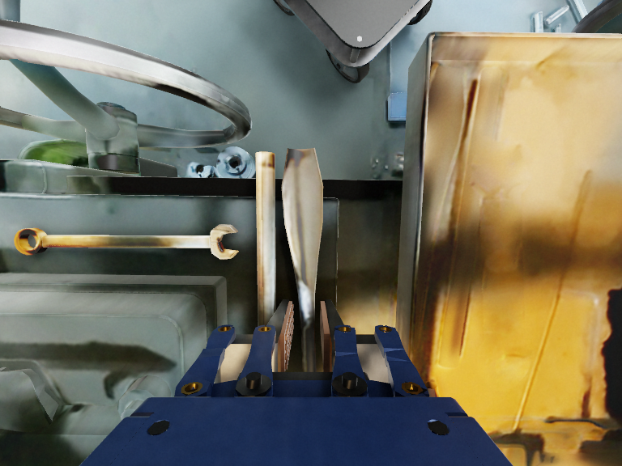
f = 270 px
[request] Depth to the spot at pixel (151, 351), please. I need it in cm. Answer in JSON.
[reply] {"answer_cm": 14.5}
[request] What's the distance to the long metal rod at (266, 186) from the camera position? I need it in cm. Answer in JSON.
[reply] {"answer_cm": 18.0}
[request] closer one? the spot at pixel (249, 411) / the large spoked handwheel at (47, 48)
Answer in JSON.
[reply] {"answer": "spot at pixel (249, 411)"}
